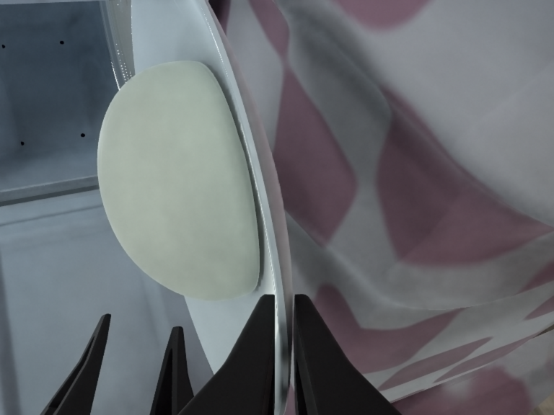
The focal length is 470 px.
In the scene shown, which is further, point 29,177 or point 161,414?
point 29,177

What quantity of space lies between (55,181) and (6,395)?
0.700 feet

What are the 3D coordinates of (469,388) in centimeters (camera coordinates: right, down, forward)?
(23.5, 22.2, 57.6)

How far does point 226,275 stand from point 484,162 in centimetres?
7.7

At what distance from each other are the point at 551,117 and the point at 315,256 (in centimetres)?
16.7

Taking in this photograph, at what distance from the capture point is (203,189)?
122mm

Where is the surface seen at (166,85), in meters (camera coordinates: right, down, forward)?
(-0.030, -0.034, 0.129)

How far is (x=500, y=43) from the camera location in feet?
0.41

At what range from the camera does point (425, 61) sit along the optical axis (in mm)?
139

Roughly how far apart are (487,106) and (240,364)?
0.09 metres

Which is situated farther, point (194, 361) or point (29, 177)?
point (29, 177)

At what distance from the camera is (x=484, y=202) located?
0.491ft

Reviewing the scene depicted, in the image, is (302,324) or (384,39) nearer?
(302,324)

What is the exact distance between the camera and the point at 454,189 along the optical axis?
0.512 feet

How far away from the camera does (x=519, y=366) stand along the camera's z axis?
616 millimetres

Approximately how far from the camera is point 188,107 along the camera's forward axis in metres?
0.12

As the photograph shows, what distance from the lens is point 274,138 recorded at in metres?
0.29

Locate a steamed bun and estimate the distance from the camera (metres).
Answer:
(169, 188), 0.123 metres
